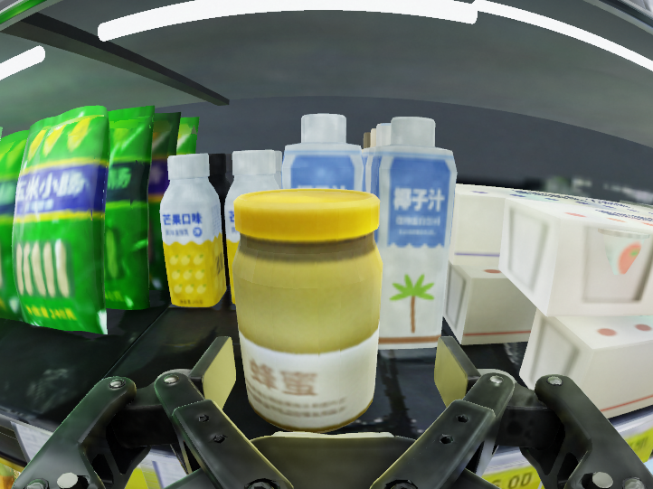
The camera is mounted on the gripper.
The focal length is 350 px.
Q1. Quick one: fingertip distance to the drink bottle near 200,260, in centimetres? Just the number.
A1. 17.1

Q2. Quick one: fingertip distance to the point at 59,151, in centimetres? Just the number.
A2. 26.1

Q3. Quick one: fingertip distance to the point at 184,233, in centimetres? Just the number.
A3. 18.0

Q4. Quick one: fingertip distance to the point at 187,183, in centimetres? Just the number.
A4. 19.3

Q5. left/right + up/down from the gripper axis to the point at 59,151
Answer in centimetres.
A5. 22.1 to the left / 11.4 up

